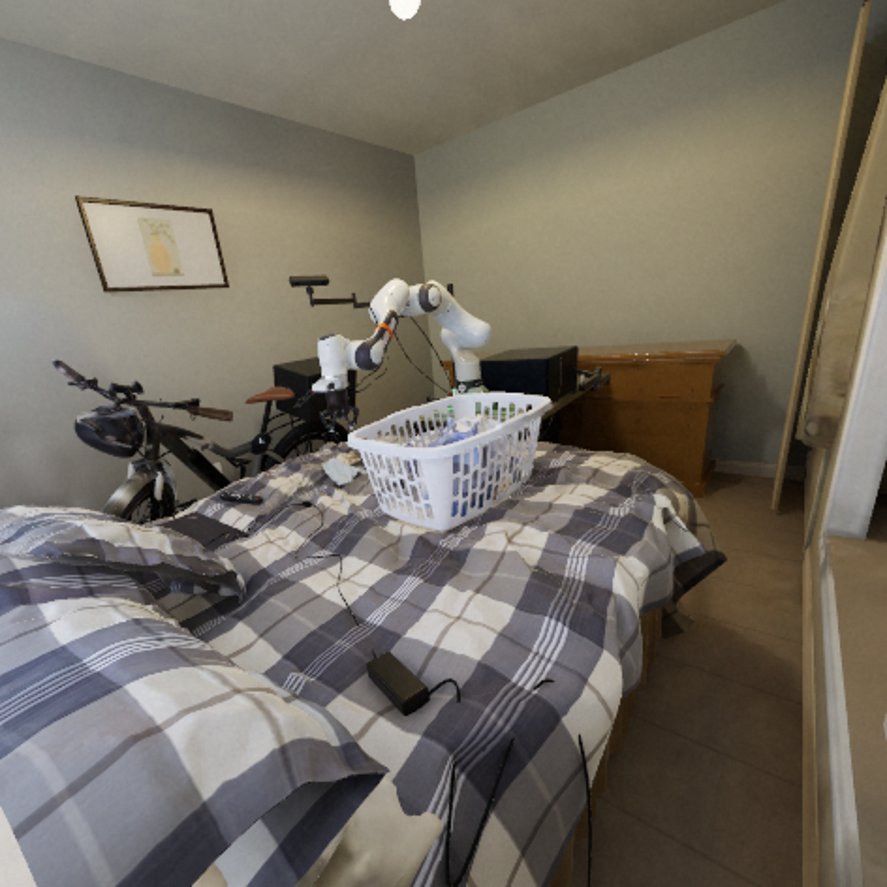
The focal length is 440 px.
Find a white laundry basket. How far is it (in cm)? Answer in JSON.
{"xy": [442, 497], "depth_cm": 111.9}
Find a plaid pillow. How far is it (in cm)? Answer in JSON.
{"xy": [17, 694], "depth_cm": 45.3}
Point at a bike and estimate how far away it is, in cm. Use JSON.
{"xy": [297, 376], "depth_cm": 239.7}
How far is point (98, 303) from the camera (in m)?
2.119
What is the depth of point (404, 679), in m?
0.673
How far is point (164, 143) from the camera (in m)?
2.242
